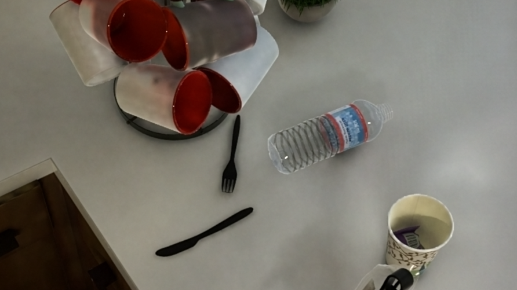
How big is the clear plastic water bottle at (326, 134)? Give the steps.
Physical size ~ 19.9 cm
Opposite edges: (270, 158), (391, 109)
Size in the image = sqrt((391 - 270)**2 + (158 - 109)**2) = 131 px
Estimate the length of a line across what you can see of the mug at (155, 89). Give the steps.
Physical size ~ 13.5 cm
Opposite edges: (118, 77), (210, 108)
Size in the image = sqrt((210 - 118)**2 + (108 - 77)**2) = 97 px
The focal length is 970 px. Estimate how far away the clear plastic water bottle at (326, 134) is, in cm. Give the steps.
Depth = focal length * physical size / size in the image = 970 * 19.9 / 131 = 147.4 cm
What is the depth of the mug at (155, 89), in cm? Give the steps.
Depth = focal length * physical size / size in the image = 970 * 13.5 / 97 = 135.0 cm
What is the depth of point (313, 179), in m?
1.447
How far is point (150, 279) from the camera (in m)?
1.362
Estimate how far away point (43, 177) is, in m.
1.499
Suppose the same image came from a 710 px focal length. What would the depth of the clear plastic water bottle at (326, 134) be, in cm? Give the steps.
Depth = focal length * physical size / size in the image = 710 * 19.9 / 131 = 107.9 cm
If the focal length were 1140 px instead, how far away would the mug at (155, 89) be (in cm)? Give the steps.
Depth = focal length * physical size / size in the image = 1140 * 13.5 / 97 = 158.7 cm
